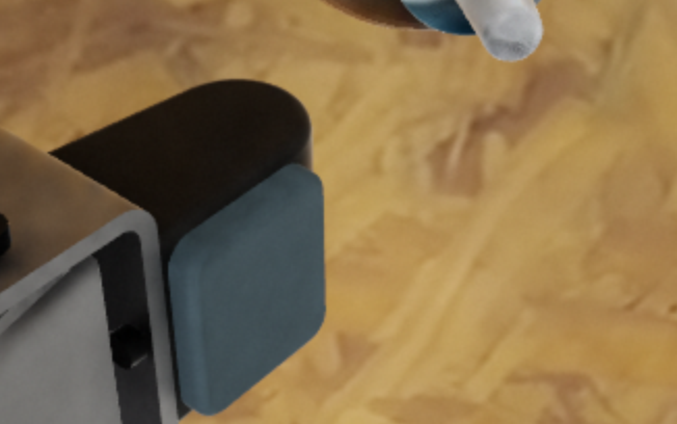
which of the spot at (399, 229) and the spot at (277, 300) does the camera see from farther away
A) the spot at (399, 229) B) the spot at (277, 300)
A)
Figure out whether the spot at (661, 339) or the spot at (210, 375) is nearer the camera.
A) the spot at (210, 375) B) the spot at (661, 339)
A)
Could you estimate how far the spot at (555, 107) is from the camera?
A) 1572 mm B) 153 mm C) 724 mm D) 333 mm
D)
Can you tell how far the spot at (636, 73) is from the camera?
A) 332 mm B) 526 mm
A)
How much distance lies between the spot at (210, 375) and the spot at (277, 300), point to point?
10 mm
Find the distance between the spot at (308, 360) and the camera.
A) 362 mm B) 205 mm C) 637 mm D) 117 mm
A)
